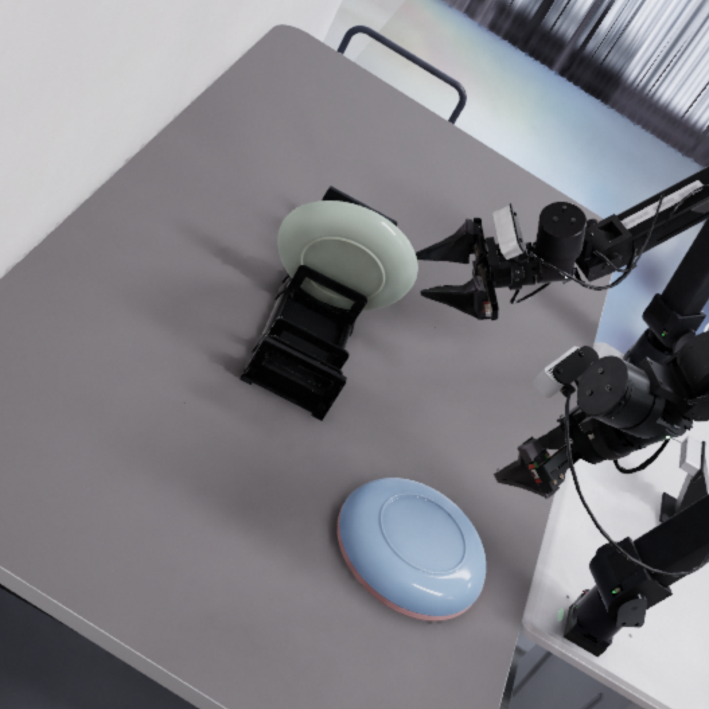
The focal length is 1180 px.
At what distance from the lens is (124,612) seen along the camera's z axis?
1.189 meters

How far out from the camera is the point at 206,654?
3.931 feet

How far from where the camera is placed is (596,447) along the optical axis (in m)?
1.175

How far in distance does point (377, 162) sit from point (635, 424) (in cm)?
103.4

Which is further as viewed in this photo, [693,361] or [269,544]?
[269,544]

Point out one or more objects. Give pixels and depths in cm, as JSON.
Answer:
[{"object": "trolley", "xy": [452, 120], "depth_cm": 313.7}, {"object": "blue plate", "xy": [406, 569], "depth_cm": 135.4}, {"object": "black dish rack", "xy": [285, 350], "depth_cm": 146.2}, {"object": "green plate", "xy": [320, 242], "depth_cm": 156.5}]

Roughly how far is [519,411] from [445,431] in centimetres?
16.2

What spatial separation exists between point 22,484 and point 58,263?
364mm

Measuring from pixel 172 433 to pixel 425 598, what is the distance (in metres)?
0.352

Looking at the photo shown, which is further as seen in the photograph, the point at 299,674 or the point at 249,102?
the point at 249,102

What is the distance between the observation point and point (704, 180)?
1594mm

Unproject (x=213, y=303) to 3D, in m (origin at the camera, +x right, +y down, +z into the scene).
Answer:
(-0.189, -0.068, 1.585)

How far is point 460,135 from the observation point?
225.1 cm

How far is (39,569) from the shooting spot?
1181 mm

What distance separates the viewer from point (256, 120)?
1954 millimetres

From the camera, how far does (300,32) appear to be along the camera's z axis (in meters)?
2.240

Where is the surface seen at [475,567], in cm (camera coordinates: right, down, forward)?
(14.6, 25.6, 140.8)

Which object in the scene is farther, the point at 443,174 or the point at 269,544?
the point at 443,174
